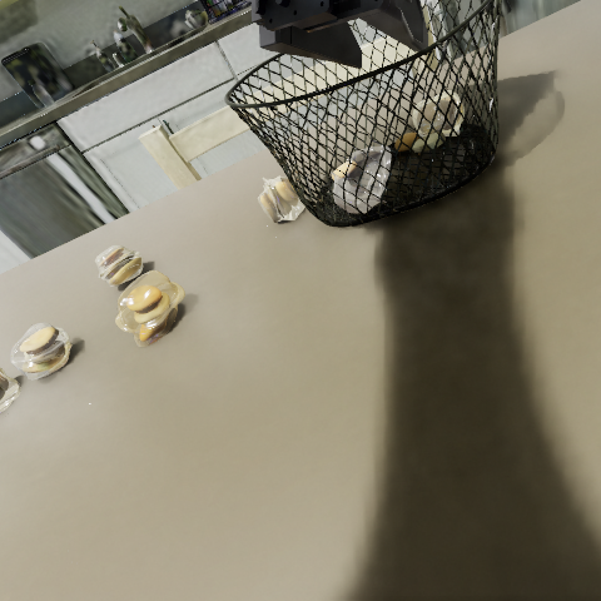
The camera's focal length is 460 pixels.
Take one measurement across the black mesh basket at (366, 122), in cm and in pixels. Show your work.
Real size ≈ 17.4 cm
Edges: (276, 162), (496, 65)
Size in the image = √((496 - 276)² + (162 - 65)²) = 240 px
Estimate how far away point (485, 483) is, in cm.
16.8
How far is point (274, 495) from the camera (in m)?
0.198
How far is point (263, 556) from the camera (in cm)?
18.0
